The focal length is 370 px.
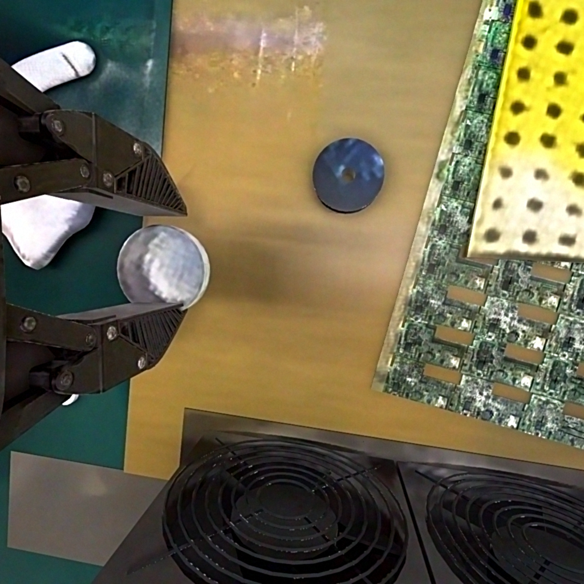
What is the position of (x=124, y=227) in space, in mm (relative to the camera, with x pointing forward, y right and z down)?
(247, -111, -43)

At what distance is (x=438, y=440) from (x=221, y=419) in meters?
0.139

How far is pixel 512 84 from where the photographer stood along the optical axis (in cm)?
20.4

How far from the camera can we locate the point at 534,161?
0.205 metres

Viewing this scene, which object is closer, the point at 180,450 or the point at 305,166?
the point at 305,166

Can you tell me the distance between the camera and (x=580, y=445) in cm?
22.1

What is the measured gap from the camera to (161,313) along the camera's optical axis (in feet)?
0.548

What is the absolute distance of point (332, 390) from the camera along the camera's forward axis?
9.31 inches

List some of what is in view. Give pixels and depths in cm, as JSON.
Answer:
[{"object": "small dark blue spool", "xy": [367, 178], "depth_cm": 21.0}, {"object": "green circuit board panel", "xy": [556, 383], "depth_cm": 21.8}]

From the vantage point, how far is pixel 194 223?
23.8 cm

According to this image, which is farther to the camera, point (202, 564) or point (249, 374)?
point (249, 374)

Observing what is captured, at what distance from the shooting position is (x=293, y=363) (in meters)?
0.238

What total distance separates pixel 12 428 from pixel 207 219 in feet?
0.534

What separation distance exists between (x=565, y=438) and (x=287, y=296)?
0.613 feet

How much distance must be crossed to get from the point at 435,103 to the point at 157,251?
0.179m

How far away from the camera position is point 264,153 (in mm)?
230

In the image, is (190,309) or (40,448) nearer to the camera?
(190,309)

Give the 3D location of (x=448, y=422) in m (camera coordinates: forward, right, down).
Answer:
(0.230, 0.097, 0.081)
